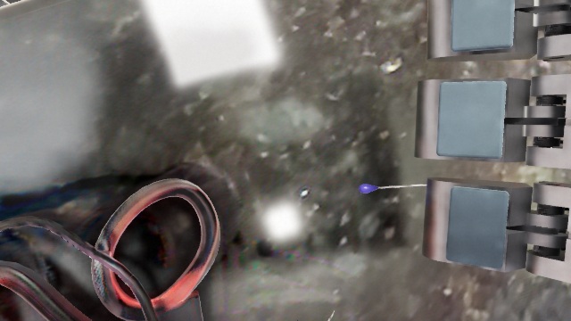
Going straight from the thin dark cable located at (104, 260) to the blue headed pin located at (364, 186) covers 95 mm.
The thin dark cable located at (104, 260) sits 133 mm from the camera.
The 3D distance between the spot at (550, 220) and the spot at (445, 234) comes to 29 mm.
